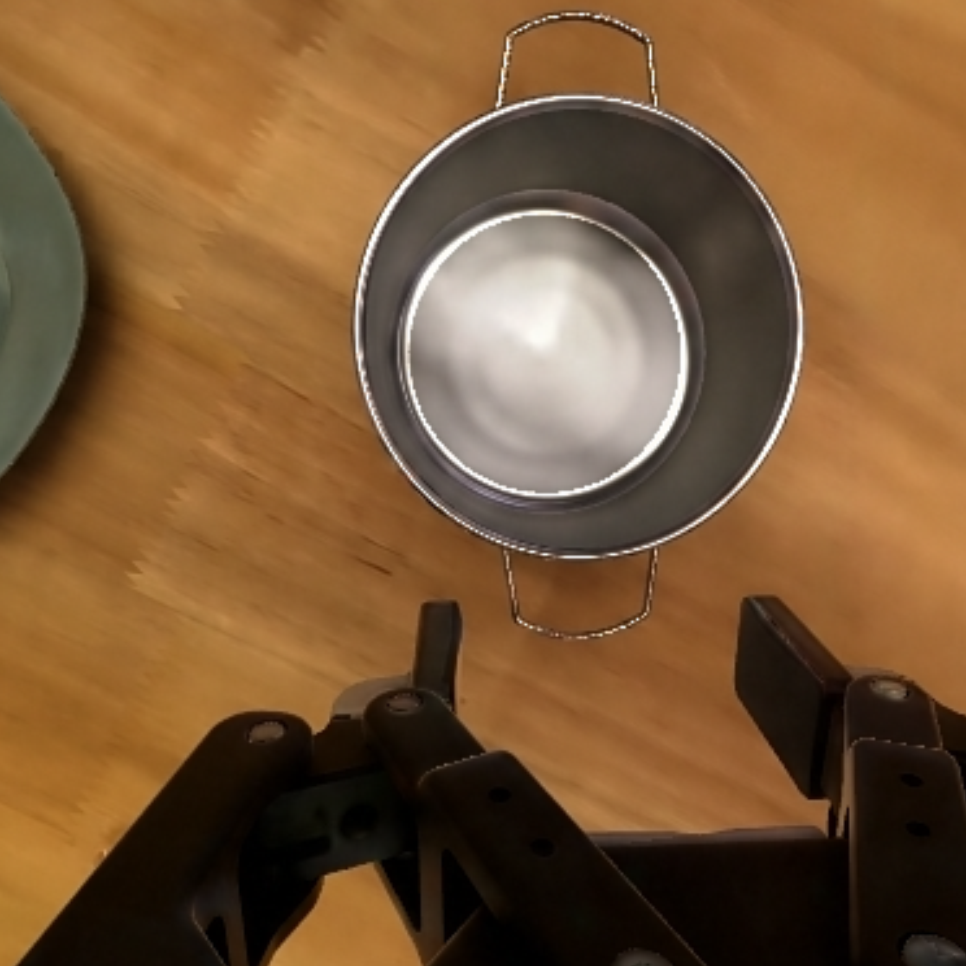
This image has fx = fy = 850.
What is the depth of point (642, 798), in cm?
26.2
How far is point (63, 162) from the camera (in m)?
0.230
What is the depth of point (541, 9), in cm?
23.4
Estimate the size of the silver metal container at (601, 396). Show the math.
Actual size ≈ 9.7 cm
Edge pixels: (436, 508), (716, 141)
Size in pixels = √((716 − 436)² + (508 − 141)²) = 462 px
